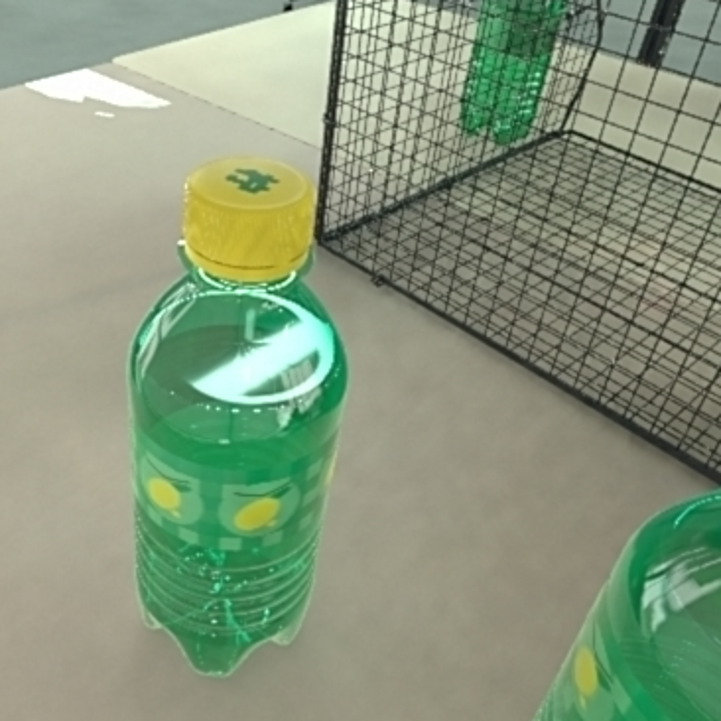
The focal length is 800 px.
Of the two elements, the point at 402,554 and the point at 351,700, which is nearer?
the point at 351,700

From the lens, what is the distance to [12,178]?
482 millimetres

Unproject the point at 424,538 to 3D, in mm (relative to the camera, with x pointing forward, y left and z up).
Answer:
(311, -23, -67)

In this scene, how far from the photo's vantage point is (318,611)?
0.279m

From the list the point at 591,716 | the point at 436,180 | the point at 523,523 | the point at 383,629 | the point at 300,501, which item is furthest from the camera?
the point at 436,180

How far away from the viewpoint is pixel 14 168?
49.3cm

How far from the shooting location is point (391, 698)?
0.260 m

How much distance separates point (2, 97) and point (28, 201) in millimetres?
173

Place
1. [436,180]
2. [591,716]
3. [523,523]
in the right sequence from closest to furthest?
[591,716] < [523,523] < [436,180]

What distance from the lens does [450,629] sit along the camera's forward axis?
283 mm

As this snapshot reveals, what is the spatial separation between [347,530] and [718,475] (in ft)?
0.530

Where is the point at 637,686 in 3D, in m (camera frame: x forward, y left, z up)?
(0.164, -0.052, -0.062)

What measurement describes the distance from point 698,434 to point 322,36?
56.7 centimetres

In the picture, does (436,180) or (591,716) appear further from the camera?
(436,180)

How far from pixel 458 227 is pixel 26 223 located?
263 mm

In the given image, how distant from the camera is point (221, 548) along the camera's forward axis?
0.209m

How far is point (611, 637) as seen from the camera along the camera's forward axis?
0.564 feet

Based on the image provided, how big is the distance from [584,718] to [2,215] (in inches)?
15.87

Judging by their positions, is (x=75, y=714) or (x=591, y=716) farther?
(x=75, y=714)

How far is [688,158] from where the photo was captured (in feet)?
2.100

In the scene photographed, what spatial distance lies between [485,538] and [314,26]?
64.6 cm

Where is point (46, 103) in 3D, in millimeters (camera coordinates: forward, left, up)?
(578, 241, 198)

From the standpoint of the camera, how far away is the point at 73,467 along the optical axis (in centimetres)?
30.9
